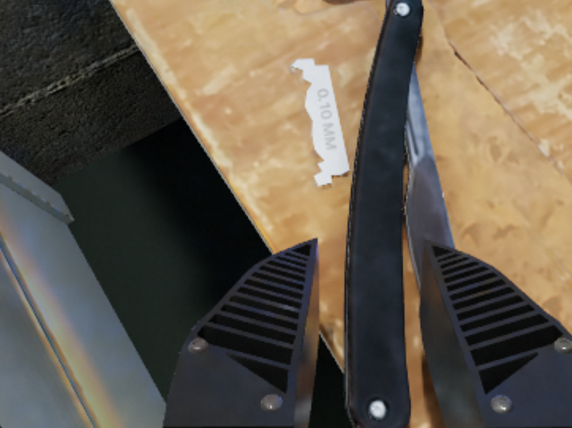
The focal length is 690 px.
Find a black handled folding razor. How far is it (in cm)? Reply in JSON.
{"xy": [386, 400], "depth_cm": 19.2}
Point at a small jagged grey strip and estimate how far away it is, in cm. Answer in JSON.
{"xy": [331, 155], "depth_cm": 22.4}
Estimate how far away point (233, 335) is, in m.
0.139
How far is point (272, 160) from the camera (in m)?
0.226
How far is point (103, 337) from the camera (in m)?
0.699
